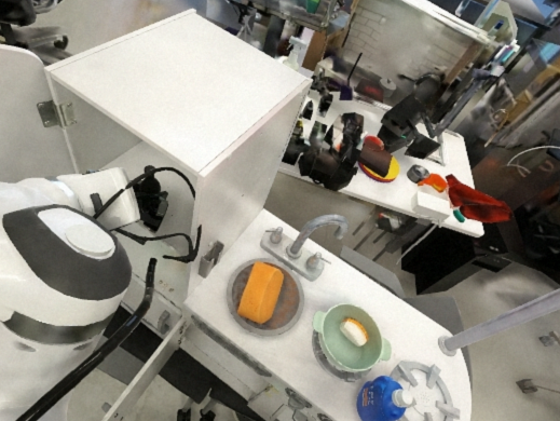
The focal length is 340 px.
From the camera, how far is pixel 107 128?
1.856 ft

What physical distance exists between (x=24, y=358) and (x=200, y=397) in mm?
848

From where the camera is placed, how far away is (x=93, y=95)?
0.411 m

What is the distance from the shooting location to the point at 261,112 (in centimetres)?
47.5

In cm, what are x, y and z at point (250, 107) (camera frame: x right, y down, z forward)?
(-4.2, -14.7, 47.6)

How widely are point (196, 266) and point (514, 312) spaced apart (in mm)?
557

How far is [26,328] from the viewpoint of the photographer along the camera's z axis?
0.256 metres

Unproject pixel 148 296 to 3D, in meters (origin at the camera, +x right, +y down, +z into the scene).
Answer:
(-0.146, 0.093, 0.379)

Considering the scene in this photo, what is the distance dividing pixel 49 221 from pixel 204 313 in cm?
44.7

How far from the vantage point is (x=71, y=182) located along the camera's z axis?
1.160 ft

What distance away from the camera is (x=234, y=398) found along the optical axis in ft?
3.266

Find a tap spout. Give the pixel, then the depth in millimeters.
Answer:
[299, 242], 739 millimeters

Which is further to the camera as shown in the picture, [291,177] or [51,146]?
[291,177]

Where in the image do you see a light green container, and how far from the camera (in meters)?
(358, 356), 0.679 meters

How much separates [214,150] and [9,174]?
0.340 meters

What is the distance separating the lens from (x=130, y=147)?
25.66 inches

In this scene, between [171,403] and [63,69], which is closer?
[63,69]

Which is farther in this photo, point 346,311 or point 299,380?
point 346,311

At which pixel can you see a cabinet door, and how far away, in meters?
(130, 396), 0.688 meters

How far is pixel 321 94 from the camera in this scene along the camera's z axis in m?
1.618

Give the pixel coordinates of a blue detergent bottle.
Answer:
[379,401]
